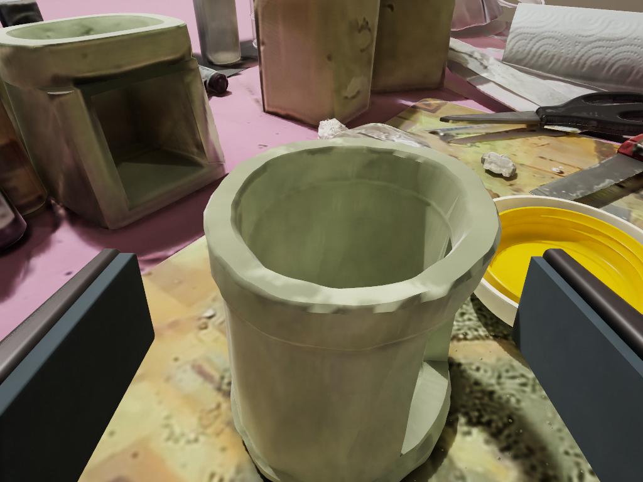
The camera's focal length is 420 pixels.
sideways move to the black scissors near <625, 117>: right: 22.5 centimeters
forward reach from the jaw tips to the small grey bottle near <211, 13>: 39.5 centimeters
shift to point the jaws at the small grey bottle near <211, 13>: left: 11.0 centimeters, up: 6.4 centimeters
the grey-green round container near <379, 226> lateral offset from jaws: right: 1.7 centimeters
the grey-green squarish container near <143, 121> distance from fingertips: 23.4 centimeters
